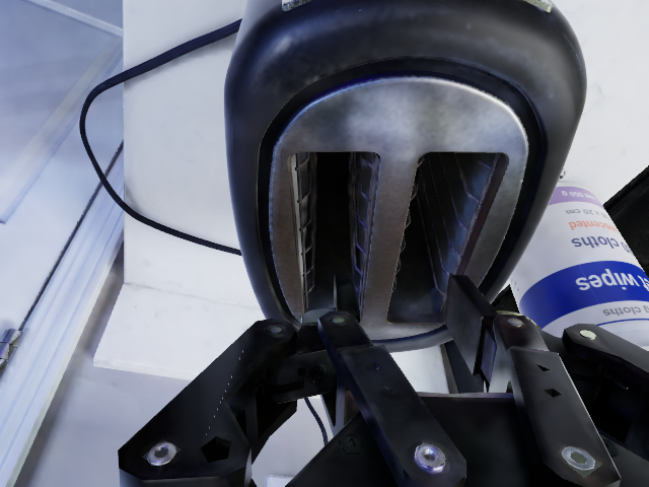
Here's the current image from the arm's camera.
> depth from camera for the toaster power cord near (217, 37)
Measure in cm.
30.8 cm
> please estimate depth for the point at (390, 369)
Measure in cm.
9.4 cm
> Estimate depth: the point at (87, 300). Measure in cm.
53.1 cm
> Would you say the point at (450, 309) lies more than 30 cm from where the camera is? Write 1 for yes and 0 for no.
0
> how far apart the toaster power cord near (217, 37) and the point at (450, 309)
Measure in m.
0.263 m
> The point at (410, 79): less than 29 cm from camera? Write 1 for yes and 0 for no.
1
